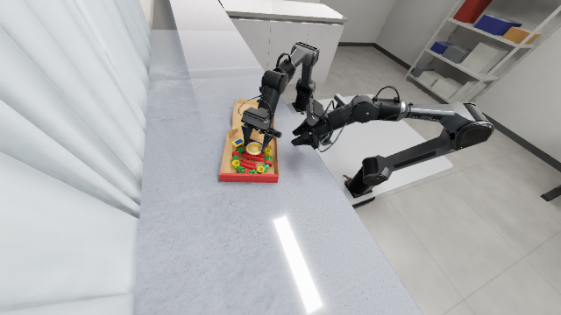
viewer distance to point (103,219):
36.6 cm
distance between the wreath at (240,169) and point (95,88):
43.4 cm
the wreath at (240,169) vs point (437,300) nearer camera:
the wreath at (240,169)
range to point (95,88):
46.3 cm
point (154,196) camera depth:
52.2 cm
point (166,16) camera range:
143.4 cm
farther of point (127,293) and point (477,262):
point (477,262)
